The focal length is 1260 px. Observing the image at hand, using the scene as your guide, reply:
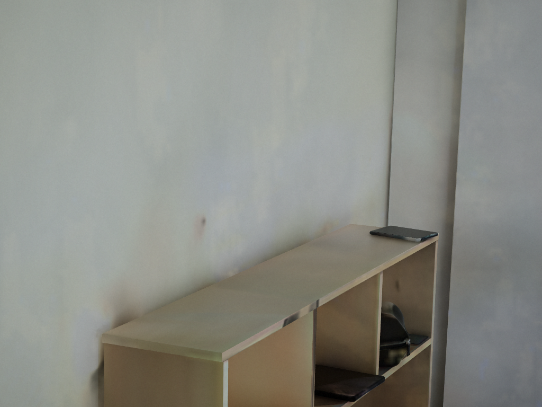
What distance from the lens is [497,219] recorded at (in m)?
3.57

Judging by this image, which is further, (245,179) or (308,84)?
(308,84)

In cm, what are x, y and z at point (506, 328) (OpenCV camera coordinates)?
(67.5, 35.7, 360.7)

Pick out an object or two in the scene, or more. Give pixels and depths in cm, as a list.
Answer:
- dark rectangular slab [405, 234]: 322.0 cm

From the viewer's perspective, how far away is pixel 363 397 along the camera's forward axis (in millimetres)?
3433

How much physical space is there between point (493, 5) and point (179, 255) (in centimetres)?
136.5

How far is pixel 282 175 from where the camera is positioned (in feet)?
9.97

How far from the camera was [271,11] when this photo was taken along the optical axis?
113.84 inches

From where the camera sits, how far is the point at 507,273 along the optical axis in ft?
11.75

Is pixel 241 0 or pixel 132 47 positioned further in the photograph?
pixel 241 0

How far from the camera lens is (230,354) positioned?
7.327 ft

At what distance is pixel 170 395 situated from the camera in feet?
7.45

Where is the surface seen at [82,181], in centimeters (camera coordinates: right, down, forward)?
(-33.4, -3.9, 224.0)

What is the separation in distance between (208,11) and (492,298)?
1424 millimetres

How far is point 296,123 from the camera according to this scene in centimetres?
308.6

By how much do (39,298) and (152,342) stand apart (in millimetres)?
230

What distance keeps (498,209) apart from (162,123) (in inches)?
54.80

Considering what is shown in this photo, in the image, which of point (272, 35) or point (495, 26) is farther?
point (495, 26)
